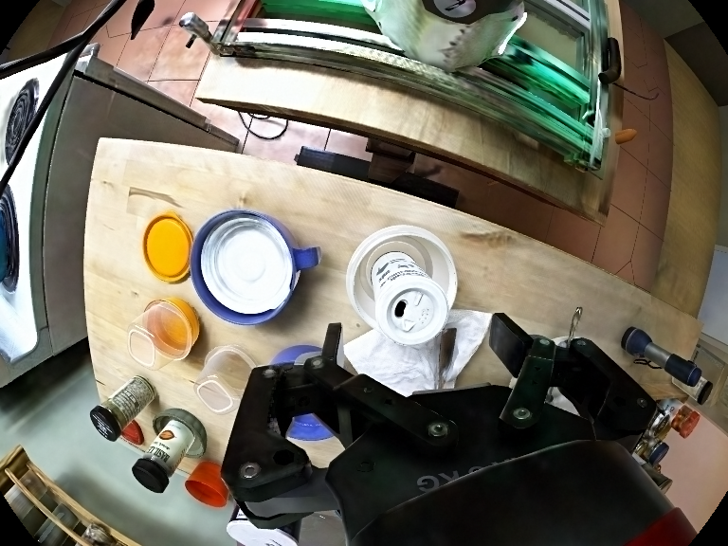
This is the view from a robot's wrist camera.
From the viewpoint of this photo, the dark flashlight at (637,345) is 28.6 cm away.
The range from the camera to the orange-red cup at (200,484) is 34.5 cm.
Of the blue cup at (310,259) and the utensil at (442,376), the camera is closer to the blue cup.
